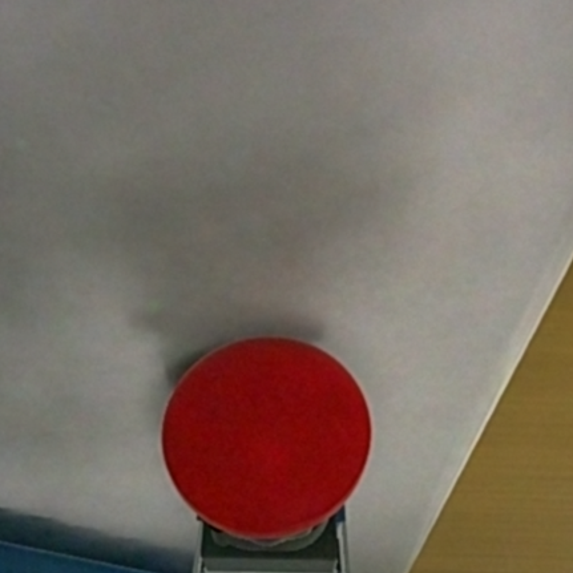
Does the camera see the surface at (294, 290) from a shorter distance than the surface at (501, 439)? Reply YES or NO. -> YES
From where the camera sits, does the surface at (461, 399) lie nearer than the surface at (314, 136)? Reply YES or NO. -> NO
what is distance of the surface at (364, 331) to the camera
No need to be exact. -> It's about 4 inches away.
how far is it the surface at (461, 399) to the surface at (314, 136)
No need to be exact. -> Around 3 inches.
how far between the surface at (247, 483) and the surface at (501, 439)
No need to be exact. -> approx 62 inches
